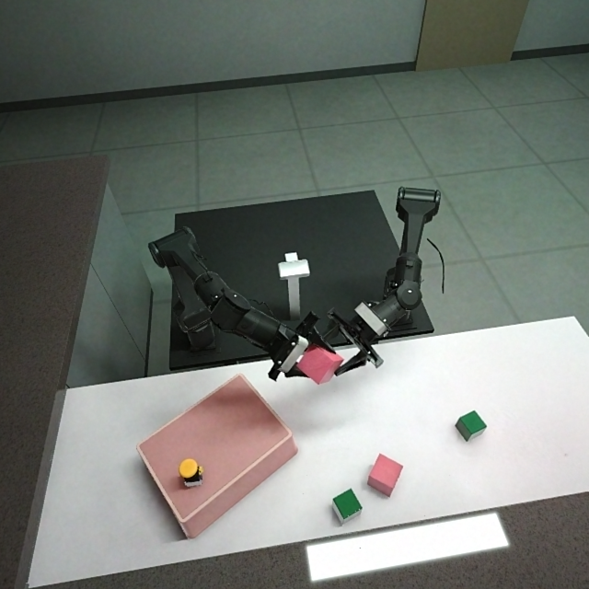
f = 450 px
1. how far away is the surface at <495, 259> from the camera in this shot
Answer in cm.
252.7 centimetres
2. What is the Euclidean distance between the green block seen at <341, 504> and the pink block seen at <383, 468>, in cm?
12.3 centimetres
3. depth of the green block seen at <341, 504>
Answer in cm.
98.0 centimetres
